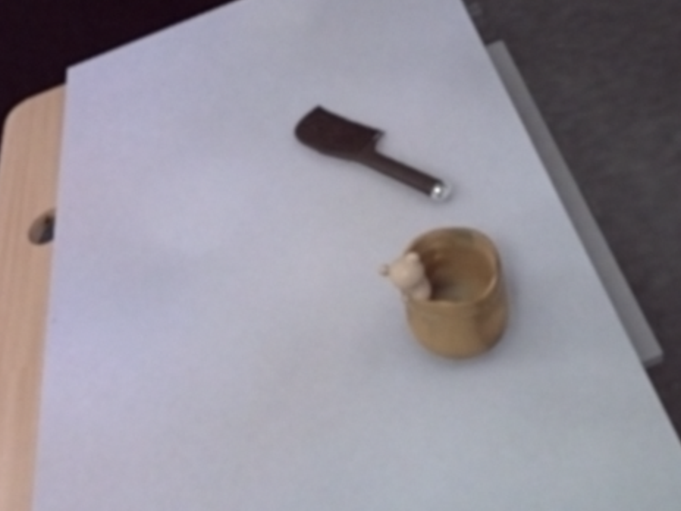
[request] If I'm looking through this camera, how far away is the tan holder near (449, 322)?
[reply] about 53.5 cm
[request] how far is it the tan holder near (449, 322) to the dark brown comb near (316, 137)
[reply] about 29.8 cm
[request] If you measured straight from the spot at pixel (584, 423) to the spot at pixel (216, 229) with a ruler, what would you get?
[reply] about 40.0 cm
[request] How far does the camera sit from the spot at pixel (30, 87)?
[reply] about 186.9 cm
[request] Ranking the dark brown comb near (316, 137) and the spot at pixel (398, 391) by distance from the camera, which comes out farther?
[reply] the dark brown comb near (316, 137)
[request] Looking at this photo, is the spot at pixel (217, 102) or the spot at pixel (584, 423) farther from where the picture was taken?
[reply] the spot at pixel (217, 102)
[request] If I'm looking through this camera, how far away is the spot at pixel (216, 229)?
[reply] about 74.1 cm
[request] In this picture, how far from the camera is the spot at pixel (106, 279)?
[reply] about 75.5 cm
